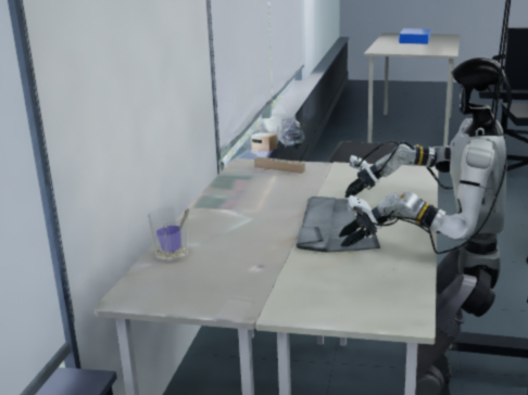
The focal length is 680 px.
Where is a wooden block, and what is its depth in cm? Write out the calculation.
Position in the image: (264, 162)
Edge pixels: (254, 161), (305, 168)
Size in pixels = √((305 − 254)² + (168 − 161)²) = 51 px
True size ≈ 20.1 cm
Depth = focal length × true size / size in pixels = 680 × 20.1 / 51 = 268.0 cm
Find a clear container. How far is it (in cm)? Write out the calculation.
Position in the image: (168, 242)
Edge pixels: (167, 206), (167, 261)
Size in pixels = 261 − 206 = 55 px
True size ≈ 15.4 cm
Depth = focal length × true size / size in pixels = 680 × 15.4 / 55 = 190.4 cm
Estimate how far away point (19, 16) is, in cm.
150.4
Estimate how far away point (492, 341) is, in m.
2.608
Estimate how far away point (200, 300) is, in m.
1.610
